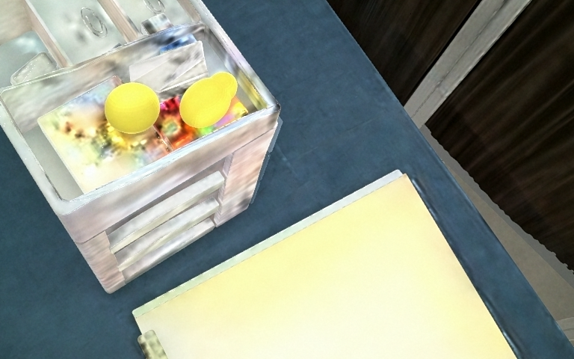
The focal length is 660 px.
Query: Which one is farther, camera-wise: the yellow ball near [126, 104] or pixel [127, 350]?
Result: pixel [127, 350]
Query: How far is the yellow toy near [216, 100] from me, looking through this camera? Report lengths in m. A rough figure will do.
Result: 0.40 metres
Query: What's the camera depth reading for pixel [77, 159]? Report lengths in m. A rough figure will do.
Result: 0.41 metres
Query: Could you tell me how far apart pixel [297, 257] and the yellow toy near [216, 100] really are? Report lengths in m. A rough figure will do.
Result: 0.24 metres
